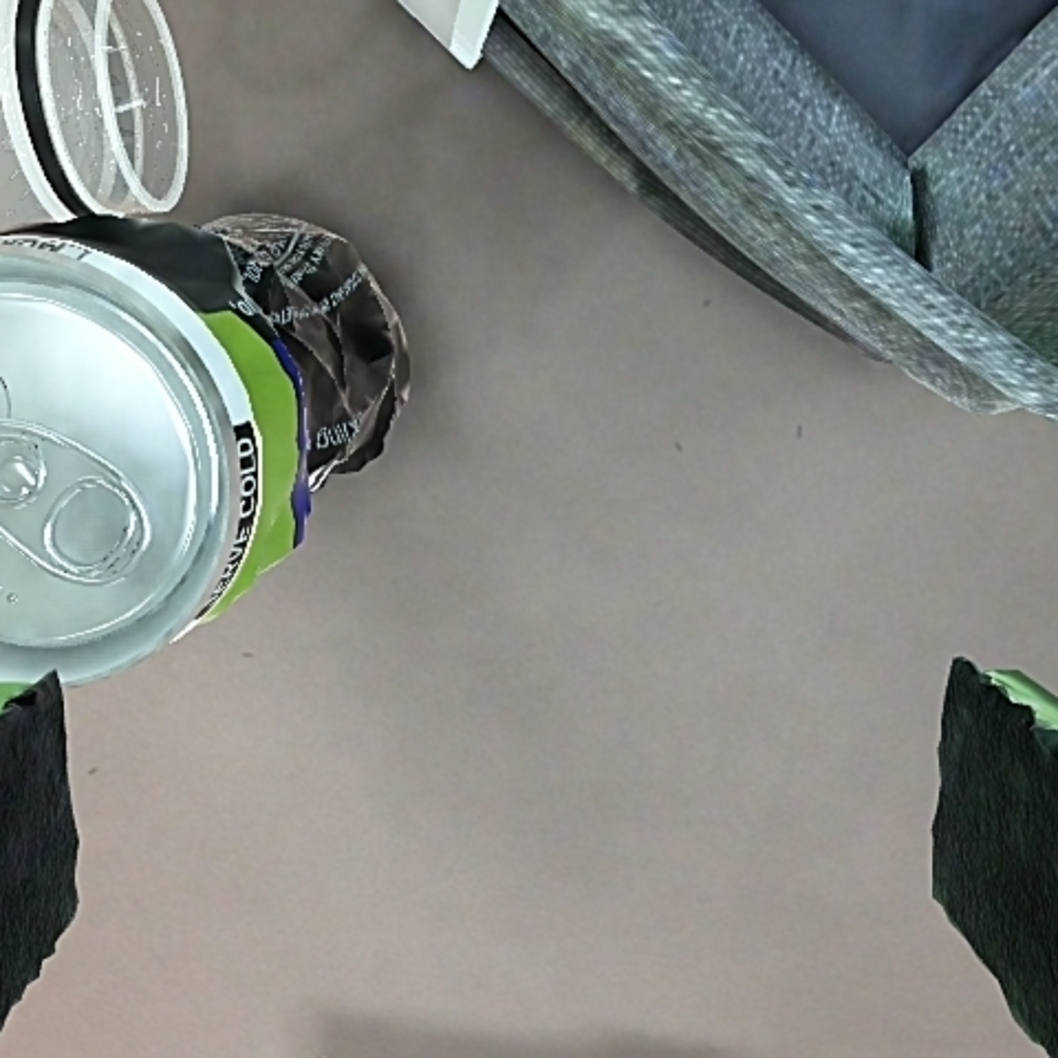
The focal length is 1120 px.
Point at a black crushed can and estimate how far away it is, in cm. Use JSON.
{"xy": [120, 422], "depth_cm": 13.5}
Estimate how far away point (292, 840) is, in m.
0.309
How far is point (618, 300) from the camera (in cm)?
25.1
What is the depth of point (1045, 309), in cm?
21.5
